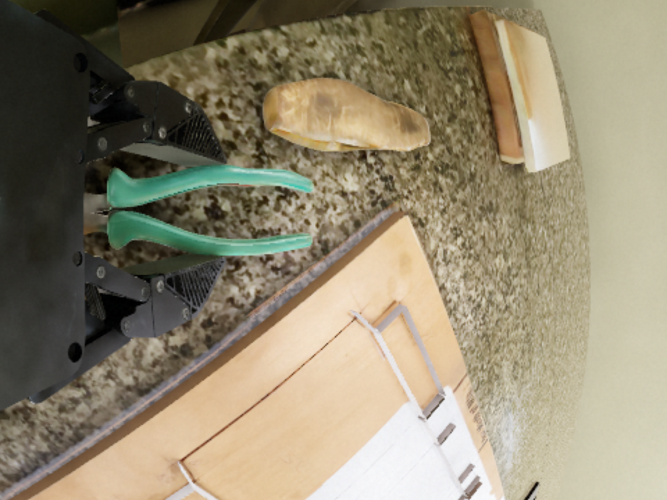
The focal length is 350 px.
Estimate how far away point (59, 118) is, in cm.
6.0
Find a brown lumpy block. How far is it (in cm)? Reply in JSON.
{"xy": [370, 117], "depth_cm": 23.8}
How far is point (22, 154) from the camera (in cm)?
5.1
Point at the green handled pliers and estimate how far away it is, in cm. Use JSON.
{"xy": [118, 193], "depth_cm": 15.9}
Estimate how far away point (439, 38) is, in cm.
34.0
